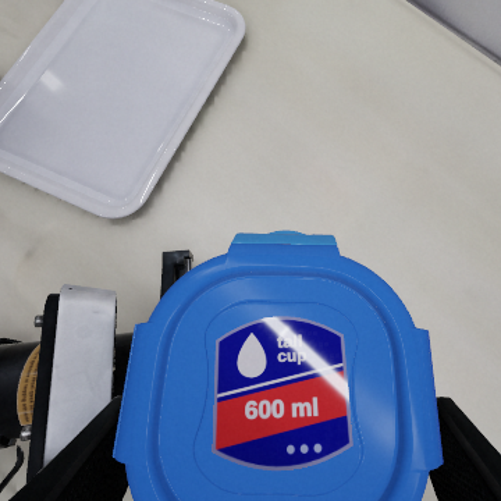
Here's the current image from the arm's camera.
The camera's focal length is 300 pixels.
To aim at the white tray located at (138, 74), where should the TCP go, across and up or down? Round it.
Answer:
The sideways and vertical offset from the gripper's axis to the white tray is 16 cm to the left and 12 cm up.
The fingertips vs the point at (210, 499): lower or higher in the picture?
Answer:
In the picture, the fingertips appear higher than the point at (210, 499).
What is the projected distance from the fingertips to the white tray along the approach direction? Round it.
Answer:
The gripper's remaining advance to be level with the white tray is 29 cm.
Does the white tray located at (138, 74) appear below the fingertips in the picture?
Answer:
No.
